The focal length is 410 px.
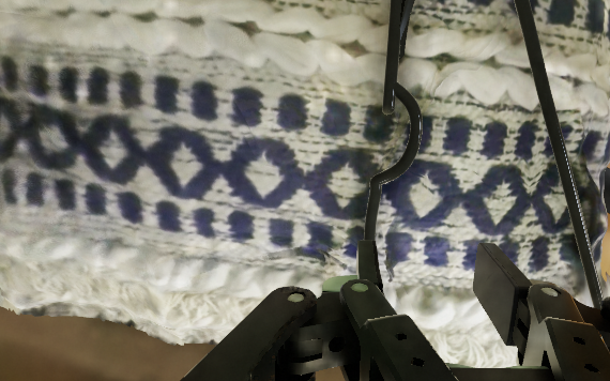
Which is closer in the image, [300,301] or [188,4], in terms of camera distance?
[300,301]

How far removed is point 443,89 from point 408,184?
5.2 cm

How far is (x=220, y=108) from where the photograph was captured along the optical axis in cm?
21.9

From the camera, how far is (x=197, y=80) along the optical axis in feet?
0.725

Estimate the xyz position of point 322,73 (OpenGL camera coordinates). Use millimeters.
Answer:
(9, 59, -205)

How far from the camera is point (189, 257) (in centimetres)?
25.1

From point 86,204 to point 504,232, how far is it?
0.818ft

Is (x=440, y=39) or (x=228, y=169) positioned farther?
(x=228, y=169)

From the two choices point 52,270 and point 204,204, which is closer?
point 204,204

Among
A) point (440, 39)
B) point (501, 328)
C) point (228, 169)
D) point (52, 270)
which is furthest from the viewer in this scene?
point (52, 270)

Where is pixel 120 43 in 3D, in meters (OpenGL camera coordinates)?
(-0.098, 0.078, -0.228)

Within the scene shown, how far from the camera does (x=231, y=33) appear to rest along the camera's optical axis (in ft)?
0.700

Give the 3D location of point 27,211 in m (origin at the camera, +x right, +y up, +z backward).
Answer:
(-0.168, -0.013, -0.267)

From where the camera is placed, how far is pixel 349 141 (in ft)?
0.696

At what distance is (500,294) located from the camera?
135mm

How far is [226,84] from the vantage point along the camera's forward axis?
0.217 meters

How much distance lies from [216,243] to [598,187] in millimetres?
223

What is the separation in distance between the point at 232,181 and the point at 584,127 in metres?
0.194

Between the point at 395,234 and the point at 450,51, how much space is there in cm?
10.0

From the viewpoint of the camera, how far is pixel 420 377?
0.255ft

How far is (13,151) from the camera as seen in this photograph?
0.278m

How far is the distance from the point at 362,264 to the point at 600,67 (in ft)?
0.647

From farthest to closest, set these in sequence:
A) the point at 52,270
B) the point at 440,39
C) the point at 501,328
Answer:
the point at 52,270
the point at 440,39
the point at 501,328
